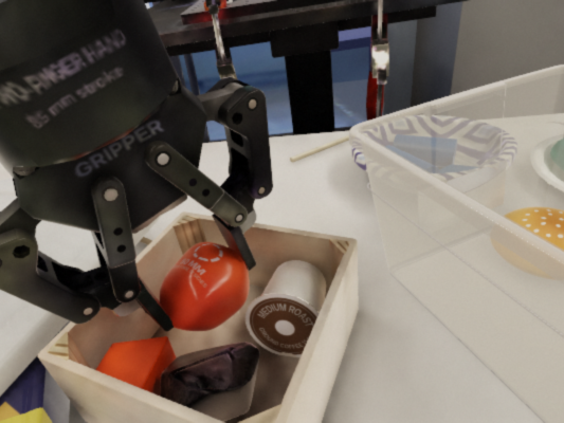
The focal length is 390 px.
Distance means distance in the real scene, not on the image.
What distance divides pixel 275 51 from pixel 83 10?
49.9 centimetres

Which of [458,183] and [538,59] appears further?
[538,59]

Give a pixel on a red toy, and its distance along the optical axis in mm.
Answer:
(204, 291), 209 mm

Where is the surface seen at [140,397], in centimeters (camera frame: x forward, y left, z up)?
(16.9, 6.2, -8.1)

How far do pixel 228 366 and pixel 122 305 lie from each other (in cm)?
6.2

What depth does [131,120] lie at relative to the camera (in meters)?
0.13

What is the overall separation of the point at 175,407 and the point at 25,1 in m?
0.15

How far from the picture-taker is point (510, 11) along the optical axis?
1371 millimetres

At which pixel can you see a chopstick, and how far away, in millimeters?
(306,152), 476 millimeters

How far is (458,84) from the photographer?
151.0cm

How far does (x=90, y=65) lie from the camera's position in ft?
0.37

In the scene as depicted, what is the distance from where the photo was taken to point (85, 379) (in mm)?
181

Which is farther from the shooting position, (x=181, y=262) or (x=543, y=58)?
(x=543, y=58)

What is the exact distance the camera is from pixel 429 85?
177.3 cm

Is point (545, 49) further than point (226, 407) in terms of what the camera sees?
Yes

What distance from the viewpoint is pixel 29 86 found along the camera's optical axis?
0.356 ft

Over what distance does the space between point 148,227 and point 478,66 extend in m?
1.53

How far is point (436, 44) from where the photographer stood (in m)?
1.64

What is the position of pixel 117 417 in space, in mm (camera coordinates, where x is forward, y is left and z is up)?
(195, 82, -103)
